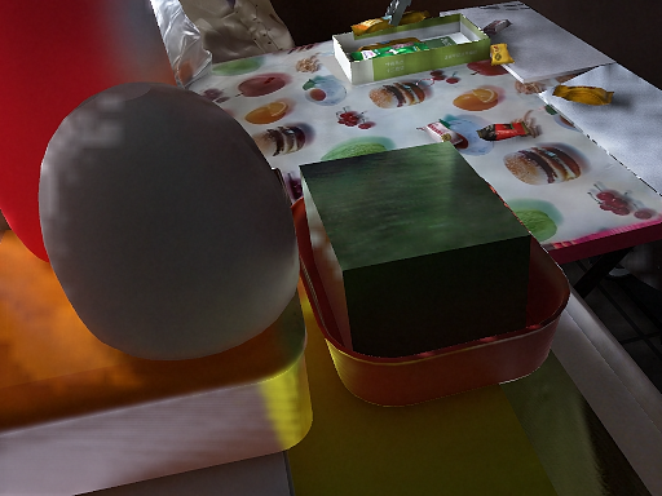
[INFO] closer to viewer the long gold snack stick at pixel [370, 27] vs the spot at [388, 306]: The spot at [388, 306]
[INFO] the yellow peanut candy at pixel [601, 98] camera range: 996 millimeters
[INFO] farther-by the spot at [327, 163] vs the spot at [466, 351]: 114 millimeters
[INFO] est. distance the yellow peanut candy at pixel [601, 98] to the red black snack pack at pixel [490, 134]: 180 millimeters
[INFO] distance the long gold snack stick at pixel [370, 27] to the spot at [388, 306]: 861 millimeters
